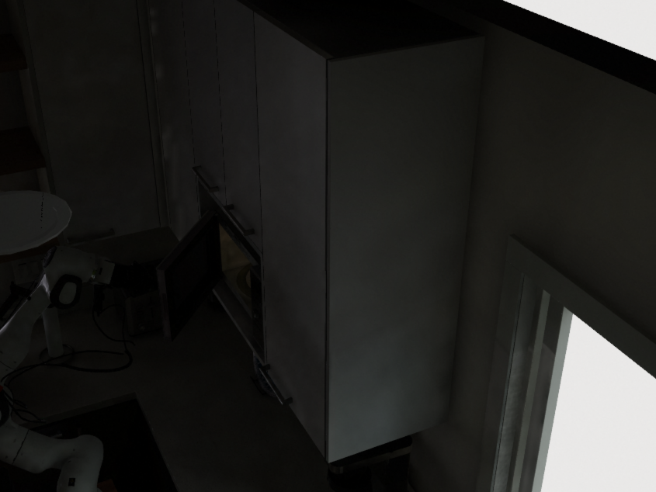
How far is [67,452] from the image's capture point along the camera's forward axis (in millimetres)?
2570

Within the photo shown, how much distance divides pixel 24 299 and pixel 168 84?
128.9 centimetres

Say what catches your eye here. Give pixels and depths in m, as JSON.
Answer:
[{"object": "cabinet door", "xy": [238, 67], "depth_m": 2.245}]

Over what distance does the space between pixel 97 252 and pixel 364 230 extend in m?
2.002

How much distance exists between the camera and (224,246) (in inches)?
116.28

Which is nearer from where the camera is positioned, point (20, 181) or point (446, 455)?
point (446, 455)

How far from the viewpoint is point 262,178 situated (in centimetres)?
226.9

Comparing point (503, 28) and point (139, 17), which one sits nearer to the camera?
point (503, 28)

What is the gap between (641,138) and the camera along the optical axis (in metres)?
1.555

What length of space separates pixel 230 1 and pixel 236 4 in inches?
1.75

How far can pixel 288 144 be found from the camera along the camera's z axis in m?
2.052

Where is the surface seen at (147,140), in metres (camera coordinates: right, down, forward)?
(-0.669, -0.394, 3.195)

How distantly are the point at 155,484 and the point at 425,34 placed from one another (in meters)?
2.298

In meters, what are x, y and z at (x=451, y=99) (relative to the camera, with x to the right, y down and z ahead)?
(0.272, -0.324, 1.931)

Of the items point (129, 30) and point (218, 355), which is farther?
point (218, 355)

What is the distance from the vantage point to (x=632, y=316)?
168.0 cm

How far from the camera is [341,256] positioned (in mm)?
1999

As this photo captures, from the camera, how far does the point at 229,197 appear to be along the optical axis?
257.8cm
